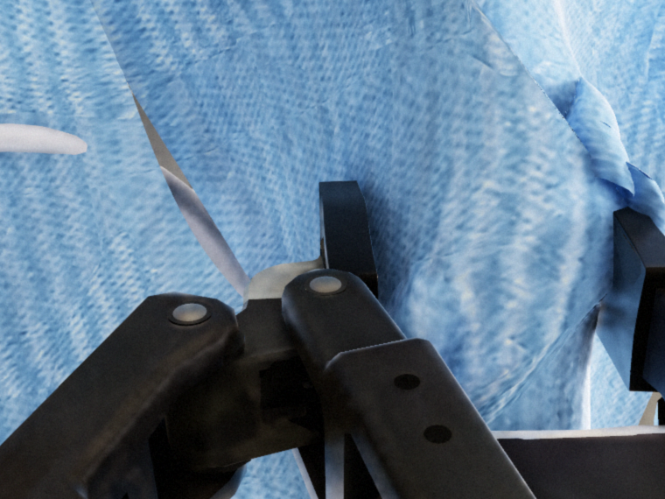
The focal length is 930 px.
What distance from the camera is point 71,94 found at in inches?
7.65

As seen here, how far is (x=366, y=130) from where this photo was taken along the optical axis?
166mm

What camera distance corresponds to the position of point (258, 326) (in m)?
0.126

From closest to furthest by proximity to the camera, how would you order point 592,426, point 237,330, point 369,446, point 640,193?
point 369,446 < point 237,330 < point 640,193 < point 592,426

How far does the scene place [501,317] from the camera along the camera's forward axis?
13.9 cm

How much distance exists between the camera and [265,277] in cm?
13.9

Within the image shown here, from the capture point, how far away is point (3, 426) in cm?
19.9

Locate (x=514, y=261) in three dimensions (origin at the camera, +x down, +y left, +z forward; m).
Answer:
(0.002, -0.028, 0.142)

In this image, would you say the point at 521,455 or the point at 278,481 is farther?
the point at 278,481

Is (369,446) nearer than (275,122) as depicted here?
Yes

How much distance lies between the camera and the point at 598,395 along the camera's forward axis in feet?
0.739

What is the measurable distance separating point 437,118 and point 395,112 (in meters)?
0.010

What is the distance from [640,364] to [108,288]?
0.113 metres

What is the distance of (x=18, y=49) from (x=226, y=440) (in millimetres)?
106

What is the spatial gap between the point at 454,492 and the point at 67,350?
136 millimetres

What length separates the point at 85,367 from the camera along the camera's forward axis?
109mm

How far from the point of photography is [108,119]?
19.8cm

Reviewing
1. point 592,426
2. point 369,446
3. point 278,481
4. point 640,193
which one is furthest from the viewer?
point 592,426

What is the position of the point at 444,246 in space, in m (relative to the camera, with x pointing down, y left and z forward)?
(0.000, -0.018, 0.146)

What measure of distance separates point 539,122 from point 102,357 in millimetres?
76

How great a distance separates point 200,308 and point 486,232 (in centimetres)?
4.8

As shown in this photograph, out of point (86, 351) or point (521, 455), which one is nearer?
point (521, 455)

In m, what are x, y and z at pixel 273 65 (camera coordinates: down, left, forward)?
(-0.037, 0.012, 0.185)
